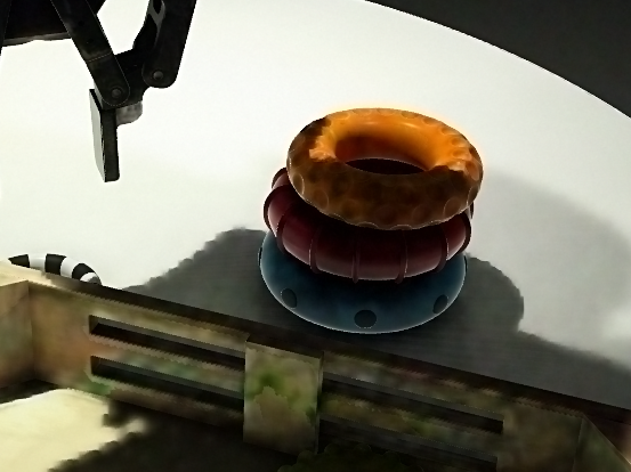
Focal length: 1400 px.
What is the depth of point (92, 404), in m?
0.590
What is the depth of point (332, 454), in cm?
55.2
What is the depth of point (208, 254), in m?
0.697
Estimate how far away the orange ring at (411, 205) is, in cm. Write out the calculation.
Actual size ≈ 8.7 cm
Edge pixels: (287, 154), (481, 182)
Size in pixels = sqrt((481 - 287)^2 + (182 - 154)^2) = 196 px
Distance from the camera = focal length * actual size / size in pixels = 1400 * 8.7 / 196 = 62.1 cm
